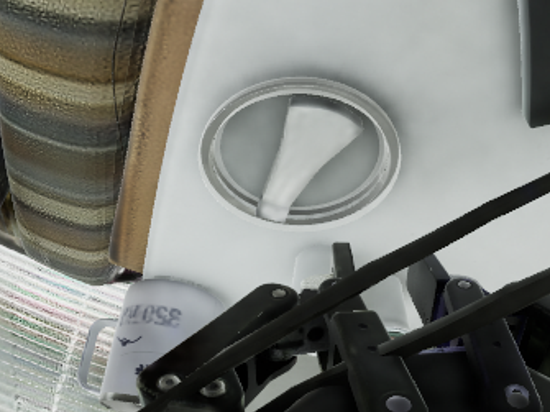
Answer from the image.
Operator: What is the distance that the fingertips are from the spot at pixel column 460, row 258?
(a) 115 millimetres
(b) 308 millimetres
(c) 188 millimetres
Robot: a
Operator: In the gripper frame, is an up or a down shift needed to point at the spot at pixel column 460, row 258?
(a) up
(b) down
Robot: b
